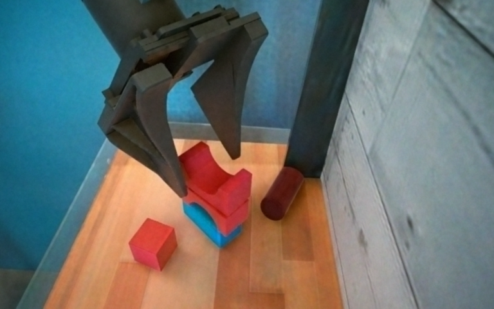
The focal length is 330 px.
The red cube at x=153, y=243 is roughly 4 cm across.
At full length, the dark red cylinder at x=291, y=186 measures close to 6 cm.
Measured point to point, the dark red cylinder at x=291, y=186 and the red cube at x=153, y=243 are 14 cm apart.
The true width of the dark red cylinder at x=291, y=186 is 3 cm.
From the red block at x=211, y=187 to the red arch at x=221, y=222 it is 3 cm.
